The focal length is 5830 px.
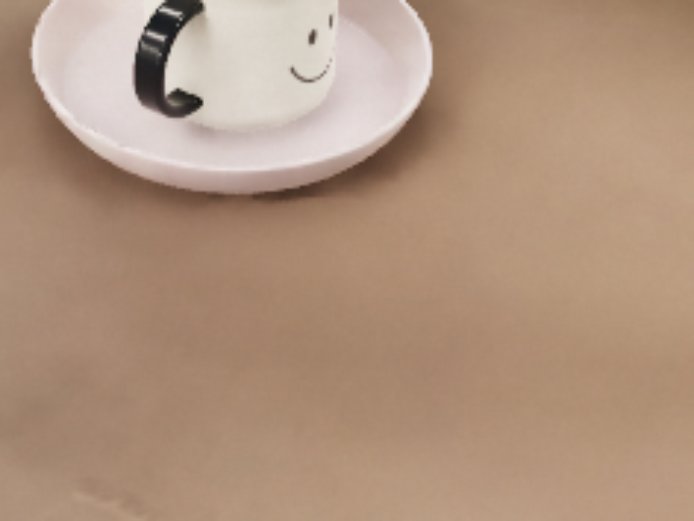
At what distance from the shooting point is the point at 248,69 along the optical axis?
2622 millimetres

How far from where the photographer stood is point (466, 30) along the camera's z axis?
8.950 feet

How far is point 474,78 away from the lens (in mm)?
2698

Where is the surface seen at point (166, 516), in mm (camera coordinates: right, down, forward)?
(-76, 107, 2435)

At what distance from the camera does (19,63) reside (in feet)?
8.84

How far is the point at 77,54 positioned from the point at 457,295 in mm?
243

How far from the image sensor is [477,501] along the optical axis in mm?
2451

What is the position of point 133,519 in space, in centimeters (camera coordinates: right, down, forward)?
(-8.9, 10.8, 243.3)

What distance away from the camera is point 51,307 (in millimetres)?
2547

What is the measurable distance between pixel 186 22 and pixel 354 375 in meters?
0.19

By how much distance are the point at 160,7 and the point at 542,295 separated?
0.21m

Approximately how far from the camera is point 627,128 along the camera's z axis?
2670 mm

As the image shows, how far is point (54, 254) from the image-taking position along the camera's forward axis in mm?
2578
